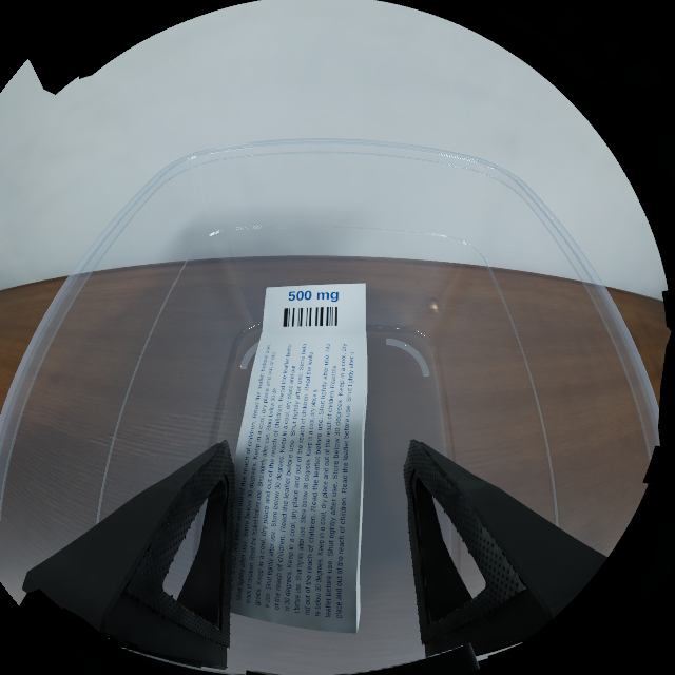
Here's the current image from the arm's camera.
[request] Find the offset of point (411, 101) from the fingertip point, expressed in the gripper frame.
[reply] 4.8 cm to the right, 14.7 cm up and 6.7 cm forward
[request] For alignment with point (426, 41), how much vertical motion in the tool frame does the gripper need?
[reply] 17.6 cm up
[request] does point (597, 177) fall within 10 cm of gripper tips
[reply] No
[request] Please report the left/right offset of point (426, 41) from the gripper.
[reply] 5.1 cm to the right
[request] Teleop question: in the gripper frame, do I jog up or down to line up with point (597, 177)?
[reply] Up
